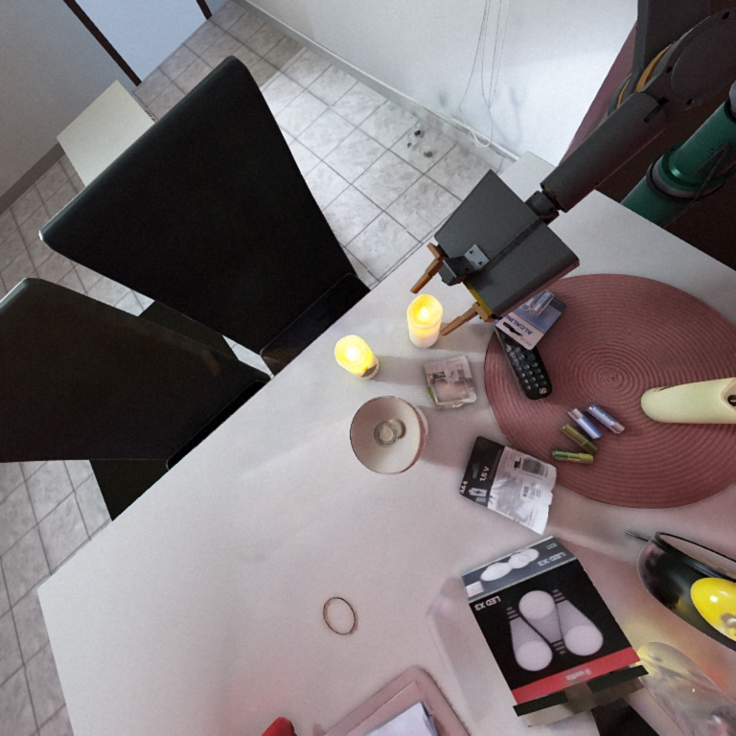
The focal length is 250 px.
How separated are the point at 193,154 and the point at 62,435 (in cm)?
78.9

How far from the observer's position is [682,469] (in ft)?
1.161

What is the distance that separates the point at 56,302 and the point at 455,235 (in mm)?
723

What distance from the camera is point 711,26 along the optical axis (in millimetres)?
180

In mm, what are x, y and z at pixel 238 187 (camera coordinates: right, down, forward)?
(-304, -422, 579)

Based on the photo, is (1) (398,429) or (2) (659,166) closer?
(1) (398,429)

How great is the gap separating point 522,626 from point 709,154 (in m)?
0.926

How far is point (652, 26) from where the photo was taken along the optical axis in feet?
0.683

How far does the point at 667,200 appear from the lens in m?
0.582

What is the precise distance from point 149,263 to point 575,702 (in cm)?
107.2

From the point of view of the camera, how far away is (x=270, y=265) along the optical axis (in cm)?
76.9

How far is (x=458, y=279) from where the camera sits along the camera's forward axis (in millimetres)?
292

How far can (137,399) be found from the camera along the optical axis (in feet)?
2.389

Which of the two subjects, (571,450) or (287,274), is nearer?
(571,450)

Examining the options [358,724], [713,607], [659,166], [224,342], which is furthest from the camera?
[224,342]

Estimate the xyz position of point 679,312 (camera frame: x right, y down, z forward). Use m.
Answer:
(0.494, -0.087, 0.392)

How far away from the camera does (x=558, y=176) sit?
242mm
